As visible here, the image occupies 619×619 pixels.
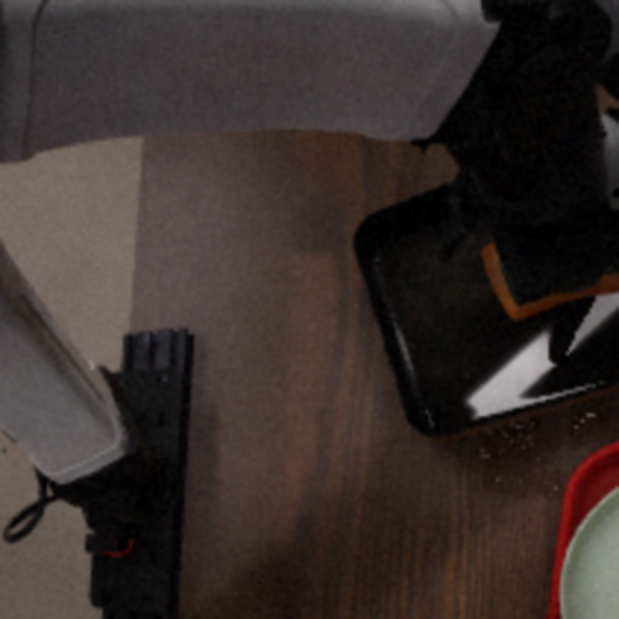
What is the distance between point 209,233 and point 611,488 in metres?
0.386

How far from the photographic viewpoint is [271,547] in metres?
0.568

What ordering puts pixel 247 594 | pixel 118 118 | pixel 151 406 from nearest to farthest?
1. pixel 118 118
2. pixel 247 594
3. pixel 151 406

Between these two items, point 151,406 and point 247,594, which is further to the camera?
point 151,406

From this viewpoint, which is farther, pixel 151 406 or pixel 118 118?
pixel 151 406

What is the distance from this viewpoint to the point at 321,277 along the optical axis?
0.653 m

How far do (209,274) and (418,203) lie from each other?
184 mm

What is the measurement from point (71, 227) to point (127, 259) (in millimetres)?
177

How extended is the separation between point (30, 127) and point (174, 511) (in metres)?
0.389

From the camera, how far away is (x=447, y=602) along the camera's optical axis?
52.6cm

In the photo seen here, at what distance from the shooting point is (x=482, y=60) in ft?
1.009

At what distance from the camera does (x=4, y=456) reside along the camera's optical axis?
58.94 inches

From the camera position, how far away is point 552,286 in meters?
0.460

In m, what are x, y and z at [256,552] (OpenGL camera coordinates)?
(-0.040, -0.192, -0.568)

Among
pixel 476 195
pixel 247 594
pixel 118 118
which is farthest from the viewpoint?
pixel 247 594

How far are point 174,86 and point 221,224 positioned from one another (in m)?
0.446

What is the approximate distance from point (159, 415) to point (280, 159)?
25.7 cm

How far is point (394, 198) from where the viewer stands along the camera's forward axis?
26.26 inches

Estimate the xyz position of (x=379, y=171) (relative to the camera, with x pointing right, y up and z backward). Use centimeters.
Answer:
(5.3, 10.7, -68.0)

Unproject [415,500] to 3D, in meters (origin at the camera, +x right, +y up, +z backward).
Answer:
(0.079, -0.143, -0.561)

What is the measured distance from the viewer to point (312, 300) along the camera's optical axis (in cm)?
64.7

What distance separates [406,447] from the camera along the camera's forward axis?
57.9cm
